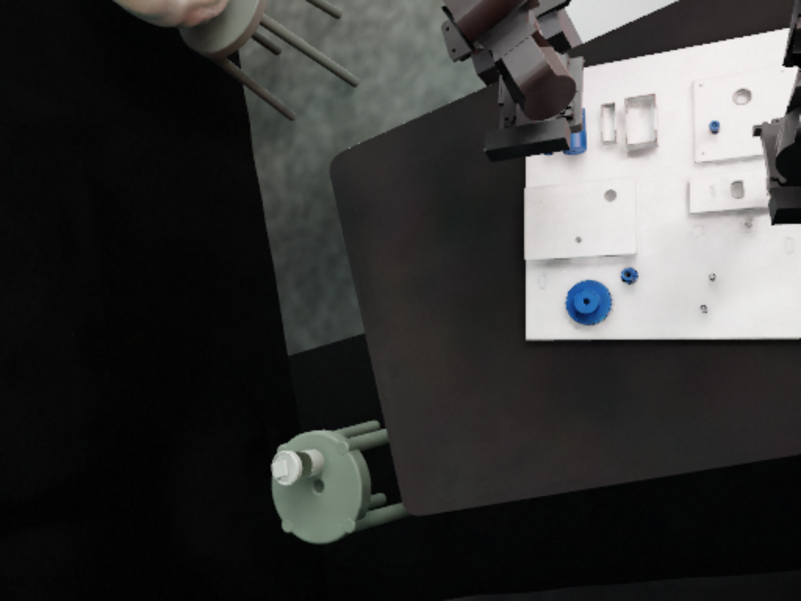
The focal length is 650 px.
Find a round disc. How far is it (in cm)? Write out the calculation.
Position in the image: (346, 492)
Opposite edges: (319, 430), (349, 533)
Size in the image = √((349 − 319)² + (533 − 430)²) = 107 px
Actual size ≈ 22.3 cm
Distance from the camera = focal length × actual size ÷ size in the image = 650 × 22.3 ÷ 107 = 135.5 cm
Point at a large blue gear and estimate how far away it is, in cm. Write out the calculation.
Position in the image: (595, 290)
Opposite edges: (572, 319), (605, 286)
Size in the image = √((605 − 572)² + (319 − 286)²) = 47 px
Actual size ≈ 6.1 cm
Distance from the camera = focal length × actual size ÷ size in the image = 650 × 6.1 ÷ 47 = 84.4 cm
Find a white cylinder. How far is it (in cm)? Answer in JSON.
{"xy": [308, 465], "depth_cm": 134.0}
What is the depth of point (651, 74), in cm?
87.1
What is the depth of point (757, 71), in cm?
80.3
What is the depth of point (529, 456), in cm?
91.1
